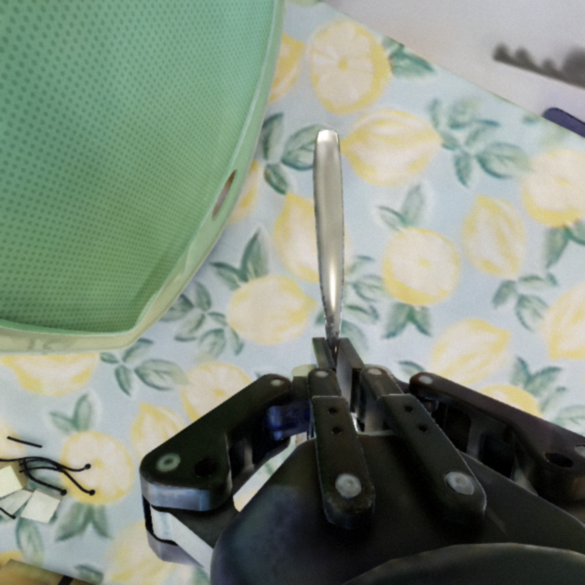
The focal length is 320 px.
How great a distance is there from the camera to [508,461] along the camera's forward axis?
106 mm

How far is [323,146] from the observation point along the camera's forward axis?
6.64 inches

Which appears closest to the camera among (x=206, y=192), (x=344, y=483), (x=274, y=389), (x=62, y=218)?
(x=344, y=483)

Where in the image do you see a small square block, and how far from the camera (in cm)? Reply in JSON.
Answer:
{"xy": [41, 509], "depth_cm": 31.4}

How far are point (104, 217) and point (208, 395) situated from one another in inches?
7.99

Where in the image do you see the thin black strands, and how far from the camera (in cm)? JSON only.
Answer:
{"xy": [61, 467], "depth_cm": 31.1}

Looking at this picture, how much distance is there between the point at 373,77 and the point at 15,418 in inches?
18.32

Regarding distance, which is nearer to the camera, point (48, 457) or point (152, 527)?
point (152, 527)

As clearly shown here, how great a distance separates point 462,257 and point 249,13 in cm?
25.9

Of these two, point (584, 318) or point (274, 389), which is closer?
point (274, 389)

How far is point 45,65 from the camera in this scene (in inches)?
4.51

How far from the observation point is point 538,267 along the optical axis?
0.309m

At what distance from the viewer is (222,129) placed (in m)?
0.220

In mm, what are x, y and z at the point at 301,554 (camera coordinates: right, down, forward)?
(2, 52, 63)

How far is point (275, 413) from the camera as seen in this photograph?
11.6 cm

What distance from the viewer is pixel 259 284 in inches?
11.88

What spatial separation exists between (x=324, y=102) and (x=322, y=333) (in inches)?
8.33

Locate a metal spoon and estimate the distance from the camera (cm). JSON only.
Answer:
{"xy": [334, 253], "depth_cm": 16.4}

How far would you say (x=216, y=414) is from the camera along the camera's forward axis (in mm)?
101

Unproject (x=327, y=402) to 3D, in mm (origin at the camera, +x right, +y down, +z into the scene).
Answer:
(11, 35, 101)
